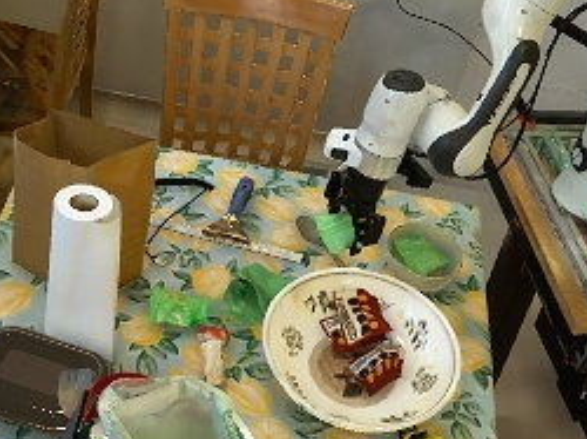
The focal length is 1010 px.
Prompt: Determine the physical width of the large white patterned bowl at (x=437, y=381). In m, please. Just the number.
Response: 0.33

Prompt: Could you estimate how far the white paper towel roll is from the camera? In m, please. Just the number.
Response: 1.49

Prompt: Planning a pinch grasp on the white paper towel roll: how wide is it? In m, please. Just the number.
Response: 0.11

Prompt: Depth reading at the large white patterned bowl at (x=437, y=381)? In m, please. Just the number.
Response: 1.65

